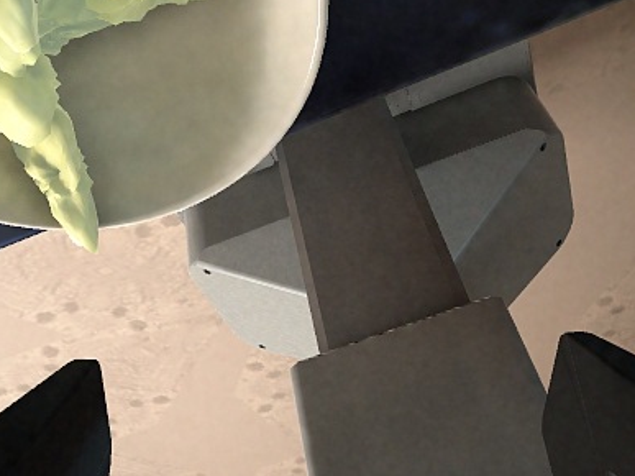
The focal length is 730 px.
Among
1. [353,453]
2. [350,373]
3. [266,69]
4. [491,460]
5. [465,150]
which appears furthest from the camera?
[465,150]

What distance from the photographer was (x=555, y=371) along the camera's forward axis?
0.268 ft

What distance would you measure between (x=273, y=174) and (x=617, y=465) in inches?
34.77

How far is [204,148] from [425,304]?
14.63 inches

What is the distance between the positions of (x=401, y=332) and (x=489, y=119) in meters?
0.425

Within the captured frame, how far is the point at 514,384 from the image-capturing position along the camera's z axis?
0.483m

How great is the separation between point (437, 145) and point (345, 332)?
376 millimetres

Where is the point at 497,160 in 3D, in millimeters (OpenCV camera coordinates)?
(206, -90, 844)

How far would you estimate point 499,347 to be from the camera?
0.503 m

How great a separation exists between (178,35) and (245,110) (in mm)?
34

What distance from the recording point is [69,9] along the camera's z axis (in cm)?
19.2

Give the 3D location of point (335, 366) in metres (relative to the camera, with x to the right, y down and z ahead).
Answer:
(0.013, 0.092, 0.534)

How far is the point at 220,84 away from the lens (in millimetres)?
220

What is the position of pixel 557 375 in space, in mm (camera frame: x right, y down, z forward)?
(26, 15, 81)

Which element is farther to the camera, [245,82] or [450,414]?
[450,414]

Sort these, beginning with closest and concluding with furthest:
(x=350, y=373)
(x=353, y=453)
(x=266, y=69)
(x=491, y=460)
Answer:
1. (x=266, y=69)
2. (x=491, y=460)
3. (x=353, y=453)
4. (x=350, y=373)

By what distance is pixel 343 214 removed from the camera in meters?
0.648

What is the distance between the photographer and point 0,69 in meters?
0.179

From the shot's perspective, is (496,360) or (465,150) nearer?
(496,360)

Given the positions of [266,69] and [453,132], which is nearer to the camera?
[266,69]

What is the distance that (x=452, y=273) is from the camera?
57.9cm

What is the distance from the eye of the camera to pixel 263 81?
0.208 metres

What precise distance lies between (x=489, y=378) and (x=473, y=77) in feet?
1.692
